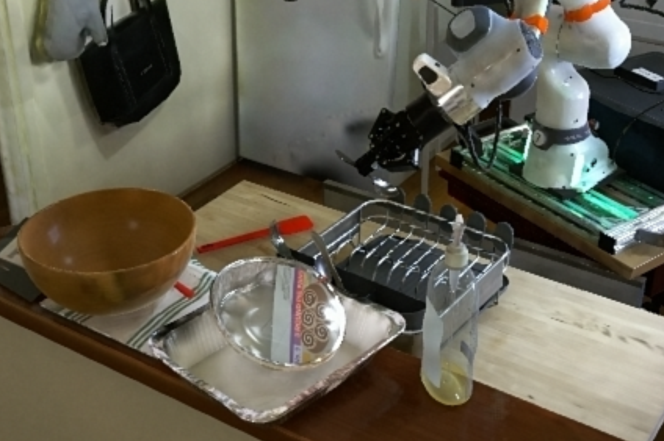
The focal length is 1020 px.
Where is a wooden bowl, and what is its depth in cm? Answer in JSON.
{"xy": [99, 249], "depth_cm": 172.0}
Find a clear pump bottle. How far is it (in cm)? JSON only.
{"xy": [445, 362], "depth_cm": 139.9}
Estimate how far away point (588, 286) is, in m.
2.12
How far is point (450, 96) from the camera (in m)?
1.60
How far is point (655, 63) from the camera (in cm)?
241.9
